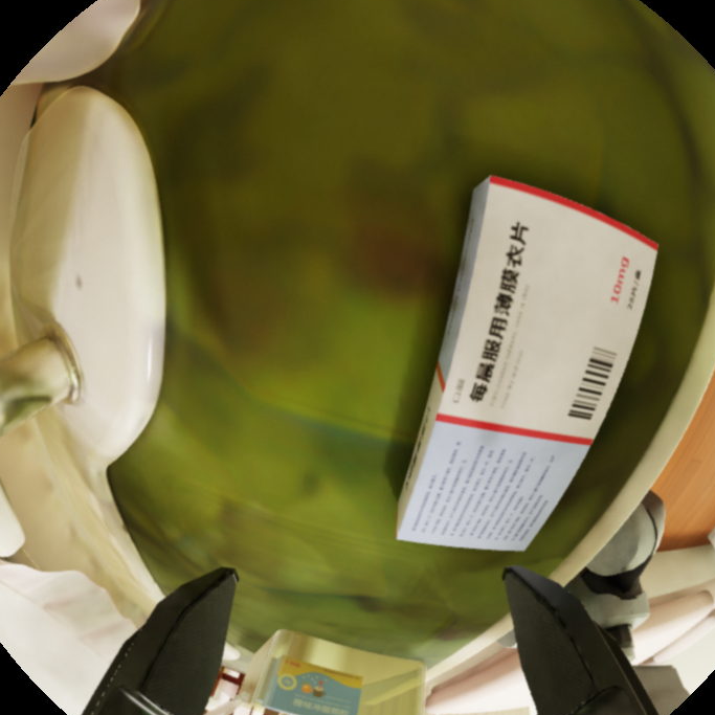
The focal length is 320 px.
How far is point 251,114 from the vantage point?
9.1cm

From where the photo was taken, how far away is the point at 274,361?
0.403ft

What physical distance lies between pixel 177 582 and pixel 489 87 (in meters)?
0.43

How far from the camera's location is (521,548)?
0.11 metres

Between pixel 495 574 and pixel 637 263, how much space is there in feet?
0.60

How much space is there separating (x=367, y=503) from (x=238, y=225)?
0.440ft

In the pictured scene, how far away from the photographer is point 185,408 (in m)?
0.14

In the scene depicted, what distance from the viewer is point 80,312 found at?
0.390 feet

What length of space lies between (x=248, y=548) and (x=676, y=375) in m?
0.26

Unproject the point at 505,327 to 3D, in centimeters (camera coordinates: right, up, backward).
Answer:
(4.1, 0.9, -8.1)

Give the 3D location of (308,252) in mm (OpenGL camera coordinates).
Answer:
(-17, 37, -106)

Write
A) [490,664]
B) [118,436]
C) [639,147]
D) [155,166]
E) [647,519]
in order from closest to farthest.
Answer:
[639,147] < [155,166] < [118,436] < [647,519] < [490,664]

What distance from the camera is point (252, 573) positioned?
186 mm

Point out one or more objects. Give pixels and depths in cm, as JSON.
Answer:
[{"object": "pale yellow box", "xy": [328, 688], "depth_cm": 16.7}, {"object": "glossy cream-white stand", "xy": [117, 344], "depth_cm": 12.0}]

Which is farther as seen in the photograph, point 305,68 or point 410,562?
point 410,562

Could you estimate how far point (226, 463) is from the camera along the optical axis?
5.81 inches

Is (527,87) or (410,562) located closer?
(527,87)

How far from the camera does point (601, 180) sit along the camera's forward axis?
7.8cm
